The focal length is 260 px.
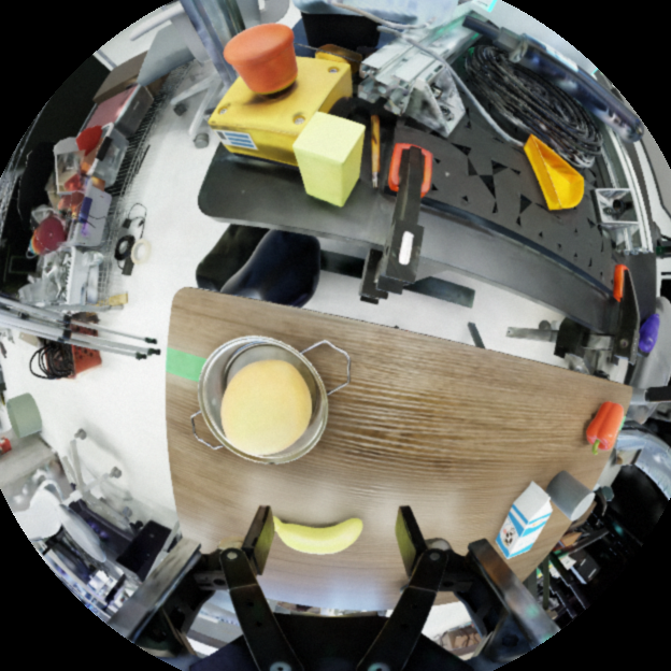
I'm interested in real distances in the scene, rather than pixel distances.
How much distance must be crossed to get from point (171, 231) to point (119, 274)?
368 millimetres

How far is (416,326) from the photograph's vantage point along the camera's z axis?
0.896m

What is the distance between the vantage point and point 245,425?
0.443 ft

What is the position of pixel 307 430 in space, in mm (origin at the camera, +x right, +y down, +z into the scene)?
(-23, 78, 198)

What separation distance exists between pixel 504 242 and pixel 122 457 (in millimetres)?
1818

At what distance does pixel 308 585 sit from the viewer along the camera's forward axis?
234 millimetres

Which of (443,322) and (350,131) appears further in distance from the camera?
(443,322)

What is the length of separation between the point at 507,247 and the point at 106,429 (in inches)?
70.80

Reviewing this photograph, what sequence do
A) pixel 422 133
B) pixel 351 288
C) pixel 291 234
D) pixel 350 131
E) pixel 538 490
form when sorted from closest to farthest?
pixel 350 131 → pixel 422 133 → pixel 538 490 → pixel 291 234 → pixel 351 288

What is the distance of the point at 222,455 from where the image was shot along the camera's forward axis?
0.691 feet

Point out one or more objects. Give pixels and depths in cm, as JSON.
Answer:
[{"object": "blue white milk carton", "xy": [531, 502], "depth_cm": 18.9}, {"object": "yellow banana", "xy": [301, 538], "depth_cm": 19.4}, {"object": "red pepper", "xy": [607, 422], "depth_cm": 17.0}, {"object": "coiled black cable", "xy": [538, 124], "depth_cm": 11.4}, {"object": "yellow emergency stop box", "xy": [280, 110], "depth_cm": 10.8}]

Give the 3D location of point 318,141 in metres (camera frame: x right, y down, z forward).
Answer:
(-0.009, -0.099, 0.105)

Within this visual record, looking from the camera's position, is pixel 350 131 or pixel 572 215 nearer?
pixel 350 131

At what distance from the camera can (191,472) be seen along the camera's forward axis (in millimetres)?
215

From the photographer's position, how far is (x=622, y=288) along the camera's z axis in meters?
0.141

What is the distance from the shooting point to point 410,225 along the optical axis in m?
0.124

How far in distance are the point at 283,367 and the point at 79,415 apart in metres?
1.901

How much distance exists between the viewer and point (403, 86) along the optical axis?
112 millimetres
